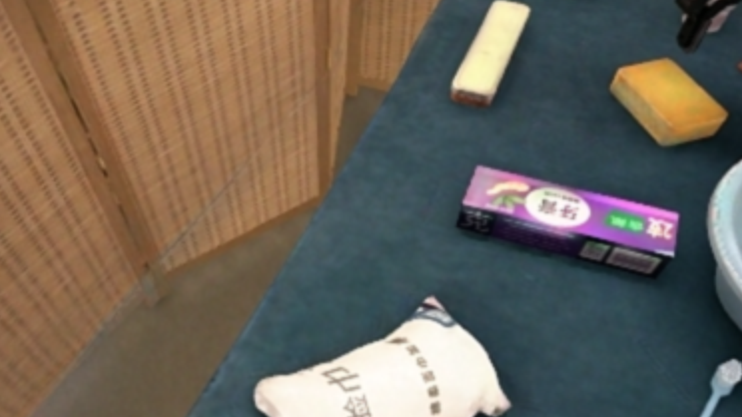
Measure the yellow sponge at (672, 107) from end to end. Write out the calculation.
Physical size ≈ 11.4 cm
Edges: (631, 65), (702, 137)
Size in the image = √((702 − 631)² + (137 − 65)²) = 101 px
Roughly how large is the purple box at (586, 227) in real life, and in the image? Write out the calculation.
Physical size ≈ 18.8 cm
Edges: (465, 198), (674, 248)
Size in the image = √((674 − 465)² + (248 − 198)²) = 215 px
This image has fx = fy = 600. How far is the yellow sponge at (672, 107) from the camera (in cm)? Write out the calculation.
Distance from the camera = focal length × physical size ÷ size in the image = 600 × 11.4 ÷ 101 = 67.7 cm
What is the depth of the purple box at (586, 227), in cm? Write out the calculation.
Distance from the camera = focal length × physical size ÷ size in the image = 600 × 18.8 ÷ 215 = 52.5 cm
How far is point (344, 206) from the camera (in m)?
0.626
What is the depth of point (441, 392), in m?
0.461
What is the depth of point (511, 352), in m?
0.521
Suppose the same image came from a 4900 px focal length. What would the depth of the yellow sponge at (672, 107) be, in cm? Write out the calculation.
Distance from the camera = focal length × physical size ÷ size in the image = 4900 × 11.4 ÷ 101 = 553.1 cm
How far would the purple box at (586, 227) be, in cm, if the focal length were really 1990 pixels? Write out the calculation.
Distance from the camera = focal length × physical size ÷ size in the image = 1990 × 18.8 ÷ 215 = 174.0 cm
